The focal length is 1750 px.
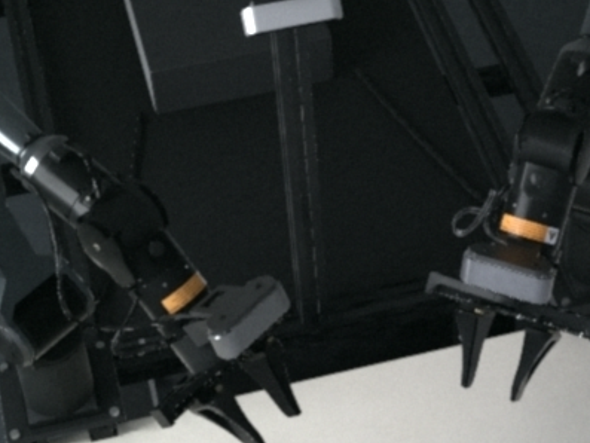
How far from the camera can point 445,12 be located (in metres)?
2.28

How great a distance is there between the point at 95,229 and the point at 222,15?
77.9 cm

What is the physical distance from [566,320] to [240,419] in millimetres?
303

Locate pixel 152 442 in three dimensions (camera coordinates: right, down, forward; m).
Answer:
(-0.149, 0.231, 1.838)

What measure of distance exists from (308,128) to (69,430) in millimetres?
402

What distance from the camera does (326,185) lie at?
82.56 inches

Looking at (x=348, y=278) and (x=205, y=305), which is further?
(x=348, y=278)

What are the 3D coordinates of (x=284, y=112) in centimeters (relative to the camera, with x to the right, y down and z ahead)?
(-1.0, -10.7, 172.2)

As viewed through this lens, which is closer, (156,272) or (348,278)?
(156,272)

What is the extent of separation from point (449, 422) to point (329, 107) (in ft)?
1.72

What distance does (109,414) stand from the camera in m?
1.83

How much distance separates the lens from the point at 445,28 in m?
2.26

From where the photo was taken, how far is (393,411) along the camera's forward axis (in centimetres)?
184.5

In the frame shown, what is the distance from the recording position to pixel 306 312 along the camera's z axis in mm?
1931

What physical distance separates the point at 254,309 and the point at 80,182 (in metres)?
0.19

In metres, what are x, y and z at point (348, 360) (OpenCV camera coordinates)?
(0.069, 0.179, 2.244)

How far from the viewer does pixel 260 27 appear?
1.57 meters

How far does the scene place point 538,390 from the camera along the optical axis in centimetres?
185.1

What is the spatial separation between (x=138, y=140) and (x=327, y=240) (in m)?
0.29

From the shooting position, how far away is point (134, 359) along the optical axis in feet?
6.33
